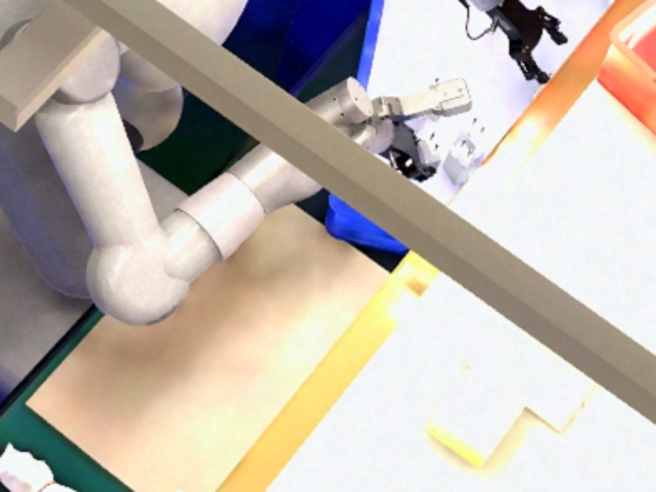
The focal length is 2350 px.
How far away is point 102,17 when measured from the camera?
195.8 cm

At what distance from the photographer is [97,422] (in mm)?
3160

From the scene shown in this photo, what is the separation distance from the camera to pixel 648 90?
2943 mm

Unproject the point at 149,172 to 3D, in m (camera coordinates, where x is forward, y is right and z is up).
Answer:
(3.920, -0.298, 0.123)

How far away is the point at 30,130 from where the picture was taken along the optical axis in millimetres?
3499

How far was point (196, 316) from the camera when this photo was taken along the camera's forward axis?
3.261 m

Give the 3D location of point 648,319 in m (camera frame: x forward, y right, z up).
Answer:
(2.870, 0.391, -0.090)

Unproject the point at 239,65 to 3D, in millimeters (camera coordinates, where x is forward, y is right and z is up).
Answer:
(1939, -73, 149)

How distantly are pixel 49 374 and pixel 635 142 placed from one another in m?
0.849

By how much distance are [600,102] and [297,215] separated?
0.550 metres

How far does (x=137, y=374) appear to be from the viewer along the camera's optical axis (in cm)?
320.4

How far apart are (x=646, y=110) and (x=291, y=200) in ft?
1.530

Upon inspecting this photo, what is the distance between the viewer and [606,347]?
1880 mm

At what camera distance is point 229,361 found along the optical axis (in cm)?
323.9

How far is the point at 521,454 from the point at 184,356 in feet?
2.113

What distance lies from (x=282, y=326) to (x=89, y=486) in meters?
0.363

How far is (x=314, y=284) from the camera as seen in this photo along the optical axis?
331.9cm
